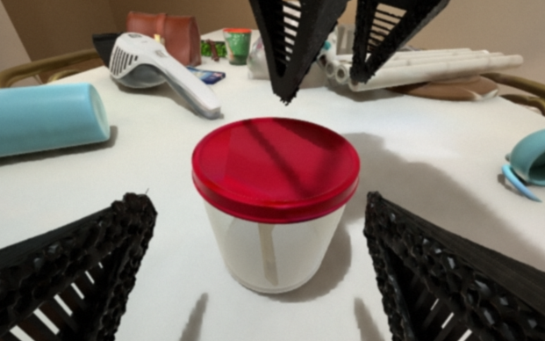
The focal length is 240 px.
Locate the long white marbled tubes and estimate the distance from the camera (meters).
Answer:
[440,71], 0.523 meters

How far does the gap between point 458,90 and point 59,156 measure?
2.340ft

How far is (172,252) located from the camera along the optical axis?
185 mm

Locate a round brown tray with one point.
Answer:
[455,90]

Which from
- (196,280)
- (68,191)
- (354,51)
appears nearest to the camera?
(196,280)

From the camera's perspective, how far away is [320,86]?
560mm

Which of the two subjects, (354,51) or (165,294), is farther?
(354,51)

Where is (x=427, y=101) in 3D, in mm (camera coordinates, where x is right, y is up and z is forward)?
(331, 148, 500)

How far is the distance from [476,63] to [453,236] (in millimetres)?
727

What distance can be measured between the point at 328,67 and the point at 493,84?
39.2 centimetres

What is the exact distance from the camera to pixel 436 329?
0.069 m

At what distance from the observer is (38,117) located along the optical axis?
259 mm

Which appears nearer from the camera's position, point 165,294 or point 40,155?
point 165,294

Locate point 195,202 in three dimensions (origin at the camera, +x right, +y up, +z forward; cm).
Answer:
(-7.4, -3.0, 23.1)

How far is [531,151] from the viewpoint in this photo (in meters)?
0.247

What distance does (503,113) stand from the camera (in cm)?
45.2

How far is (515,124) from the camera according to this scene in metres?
0.411

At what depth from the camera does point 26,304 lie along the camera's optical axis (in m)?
0.054

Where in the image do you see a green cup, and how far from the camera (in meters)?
(235, 43), 0.686 meters

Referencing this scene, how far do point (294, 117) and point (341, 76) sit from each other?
0.593 ft
